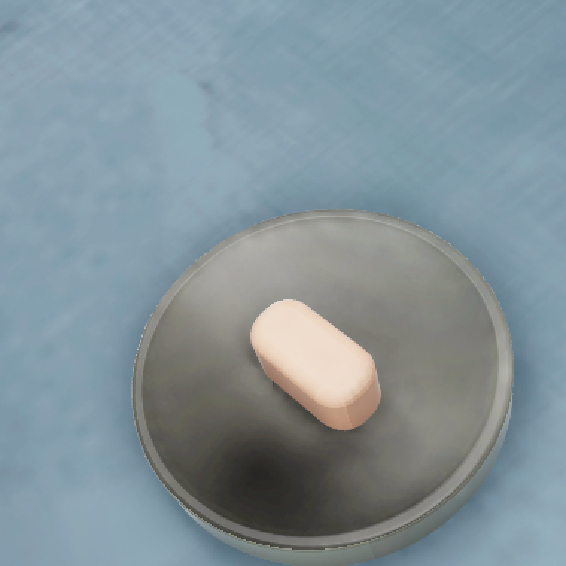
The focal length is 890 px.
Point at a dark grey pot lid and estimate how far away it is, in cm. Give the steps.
Position in the image: (298, 338)
Edge pixels: (131, 388), (512, 388)
Span in pixels = 512 - 131 = 381 px
Real span: about 5.7 cm
Distance from the camera = focal length * real span / span in pixels = 890 * 5.7 / 381 = 13.3 cm
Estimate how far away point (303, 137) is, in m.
0.167
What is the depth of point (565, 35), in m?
0.161
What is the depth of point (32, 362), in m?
0.160
